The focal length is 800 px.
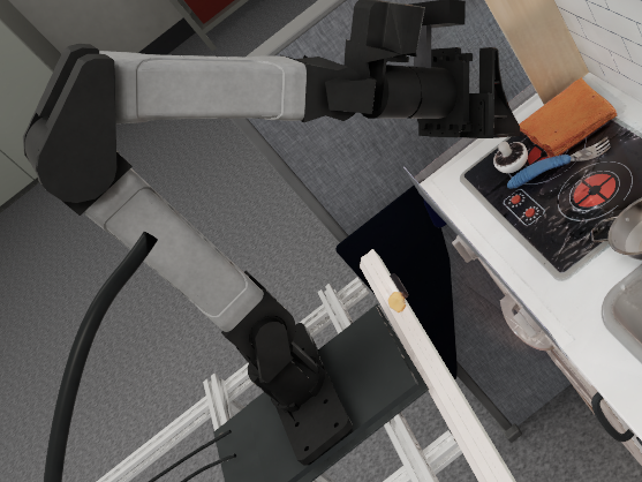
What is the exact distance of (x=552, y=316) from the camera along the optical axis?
81.2 cm

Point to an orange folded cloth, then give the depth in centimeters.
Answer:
[584,106], 98.6 centimeters

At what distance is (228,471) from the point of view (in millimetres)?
949

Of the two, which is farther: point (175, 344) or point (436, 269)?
point (175, 344)

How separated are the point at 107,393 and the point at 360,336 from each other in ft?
5.705

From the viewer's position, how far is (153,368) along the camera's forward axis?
2.461 metres

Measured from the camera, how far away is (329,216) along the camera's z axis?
1193 millimetres

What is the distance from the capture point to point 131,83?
0.714 metres

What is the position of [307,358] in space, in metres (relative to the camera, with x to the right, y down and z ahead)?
(-0.014, 0.132, 0.913)

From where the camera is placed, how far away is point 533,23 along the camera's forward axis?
993mm

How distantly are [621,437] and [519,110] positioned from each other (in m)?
0.474

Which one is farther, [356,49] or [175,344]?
[175,344]

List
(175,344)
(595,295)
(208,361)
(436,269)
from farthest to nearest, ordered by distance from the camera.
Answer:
(175,344)
(208,361)
(436,269)
(595,295)

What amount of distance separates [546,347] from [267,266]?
1.547m

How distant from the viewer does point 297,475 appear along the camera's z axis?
0.868 m

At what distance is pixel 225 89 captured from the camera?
29.85 inches

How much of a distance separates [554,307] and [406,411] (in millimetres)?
970

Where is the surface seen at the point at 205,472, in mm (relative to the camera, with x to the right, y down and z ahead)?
(-275, 561, 2007)

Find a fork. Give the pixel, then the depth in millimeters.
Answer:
(554, 160), 944 millimeters
